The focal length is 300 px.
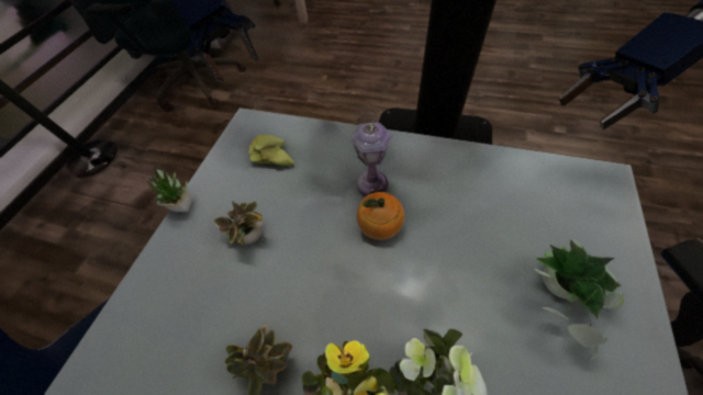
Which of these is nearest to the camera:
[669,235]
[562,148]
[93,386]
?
[93,386]

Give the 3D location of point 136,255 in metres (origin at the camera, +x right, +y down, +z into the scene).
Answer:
(-1.084, 0.291, 1.505)

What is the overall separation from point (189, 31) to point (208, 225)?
5.547 ft

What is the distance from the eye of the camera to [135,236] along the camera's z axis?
1.564m

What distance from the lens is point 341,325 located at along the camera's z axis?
1.795 ft

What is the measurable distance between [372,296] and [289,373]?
195mm

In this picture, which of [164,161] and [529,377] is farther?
[164,161]

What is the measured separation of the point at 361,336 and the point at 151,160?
1.884 metres

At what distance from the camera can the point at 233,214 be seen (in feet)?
2.013

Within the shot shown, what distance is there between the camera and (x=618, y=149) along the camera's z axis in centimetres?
162.3

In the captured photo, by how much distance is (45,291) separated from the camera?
4.719 feet

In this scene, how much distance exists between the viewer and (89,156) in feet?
6.075

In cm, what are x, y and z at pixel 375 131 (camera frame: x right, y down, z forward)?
(4.3, -12.2, 54.8)

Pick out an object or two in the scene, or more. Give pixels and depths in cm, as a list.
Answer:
- green leafy plant (595, 278): 48.9 cm
- orange jar (394, 225): 58.9 cm
- yellow cloth (265, 154): 75.3 cm
- brown green succulent (244, 362): 47.5 cm

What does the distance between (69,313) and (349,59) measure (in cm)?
221.4

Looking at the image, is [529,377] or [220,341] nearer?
[529,377]

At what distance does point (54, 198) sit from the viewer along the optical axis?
1.748 m

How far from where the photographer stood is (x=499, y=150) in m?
0.734
